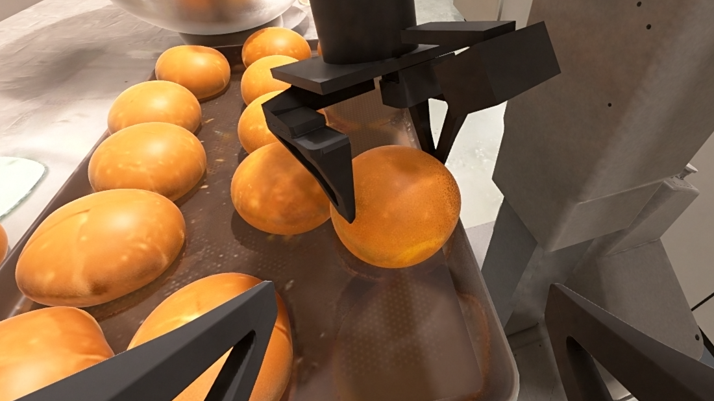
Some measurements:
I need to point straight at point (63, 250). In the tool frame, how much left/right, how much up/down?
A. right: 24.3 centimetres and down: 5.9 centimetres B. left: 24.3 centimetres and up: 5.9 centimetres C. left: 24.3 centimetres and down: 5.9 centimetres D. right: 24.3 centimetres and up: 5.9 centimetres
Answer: C.
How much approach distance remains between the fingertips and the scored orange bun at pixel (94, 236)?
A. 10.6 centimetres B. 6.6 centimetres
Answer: A.
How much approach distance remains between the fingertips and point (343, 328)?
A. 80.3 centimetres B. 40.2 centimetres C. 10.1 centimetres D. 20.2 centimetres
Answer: C.
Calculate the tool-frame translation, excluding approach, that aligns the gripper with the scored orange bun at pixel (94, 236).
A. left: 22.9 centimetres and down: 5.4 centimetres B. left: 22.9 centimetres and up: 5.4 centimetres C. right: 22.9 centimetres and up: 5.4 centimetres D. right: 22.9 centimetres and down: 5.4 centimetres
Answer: A.
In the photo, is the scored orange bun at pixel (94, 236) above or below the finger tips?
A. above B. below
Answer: A.
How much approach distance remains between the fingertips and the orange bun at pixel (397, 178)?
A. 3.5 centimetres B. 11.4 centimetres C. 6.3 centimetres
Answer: B.
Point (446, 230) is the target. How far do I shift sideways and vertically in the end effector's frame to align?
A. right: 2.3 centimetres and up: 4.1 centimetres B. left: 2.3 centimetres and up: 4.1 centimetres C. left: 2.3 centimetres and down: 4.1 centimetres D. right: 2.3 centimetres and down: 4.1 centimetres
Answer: D.
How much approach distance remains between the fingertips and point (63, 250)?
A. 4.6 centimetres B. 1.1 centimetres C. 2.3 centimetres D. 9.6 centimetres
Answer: D.
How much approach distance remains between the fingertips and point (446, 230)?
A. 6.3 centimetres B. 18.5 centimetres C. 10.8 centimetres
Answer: C.
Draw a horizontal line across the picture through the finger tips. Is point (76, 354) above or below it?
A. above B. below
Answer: B.
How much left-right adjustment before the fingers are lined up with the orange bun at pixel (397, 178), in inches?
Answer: Left: 0.4 inches.
